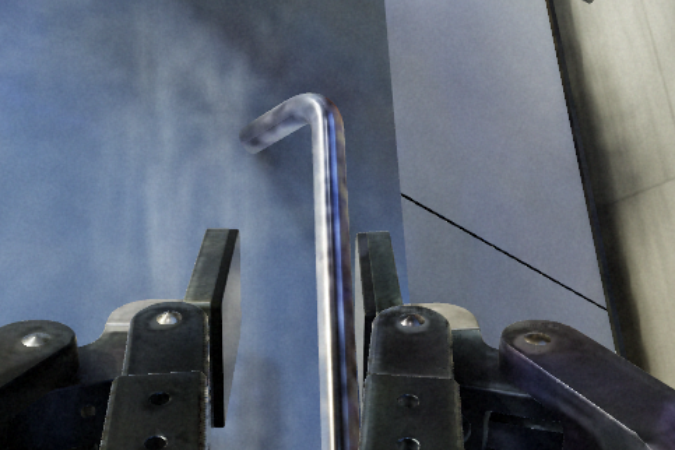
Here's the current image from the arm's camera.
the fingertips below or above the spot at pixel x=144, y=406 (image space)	above
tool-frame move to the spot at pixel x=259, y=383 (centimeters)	1.0 left, 3.7 down and 2.0 forward
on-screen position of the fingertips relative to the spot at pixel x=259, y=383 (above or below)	above
